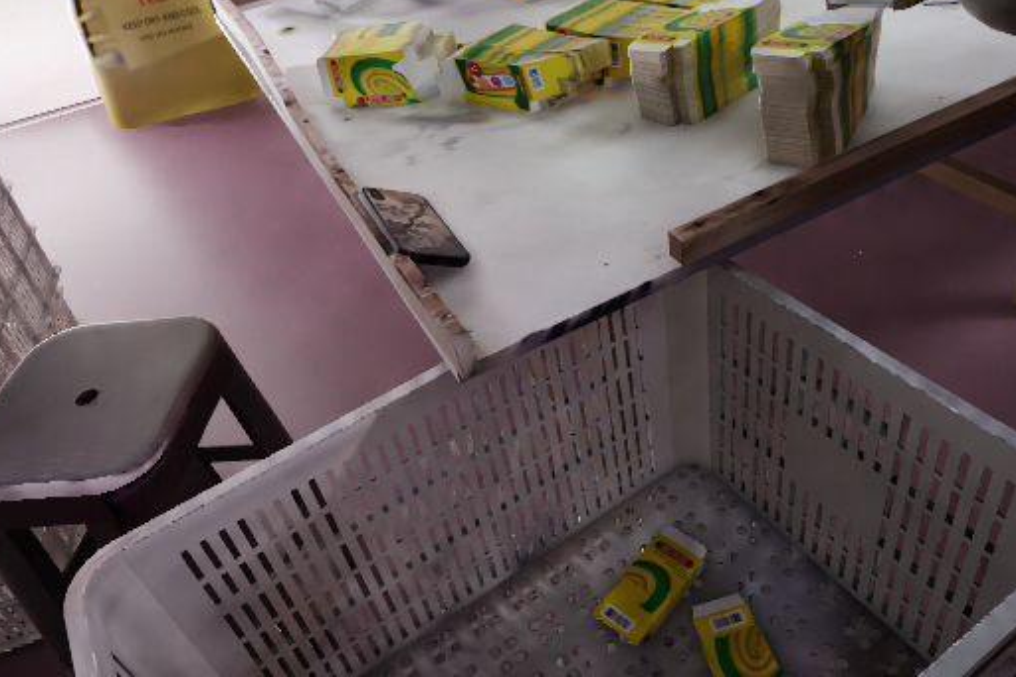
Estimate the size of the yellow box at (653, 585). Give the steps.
Actual size ~ 13.0 cm
Edges: (616, 631), (693, 538)
Size in pixels = sqrt((693 - 616)**2 + (631 - 538)**2) = 121 px
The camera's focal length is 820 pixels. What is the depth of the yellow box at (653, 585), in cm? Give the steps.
Depth = focal length * actual size / size in pixels = 820 * 13.0 / 121 = 88.1 cm
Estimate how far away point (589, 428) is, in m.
0.84
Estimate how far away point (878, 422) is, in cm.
66.1
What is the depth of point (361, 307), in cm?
183.2
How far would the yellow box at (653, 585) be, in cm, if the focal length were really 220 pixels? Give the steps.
Depth = focal length * actual size / size in pixels = 220 * 13.0 / 121 = 23.6 cm
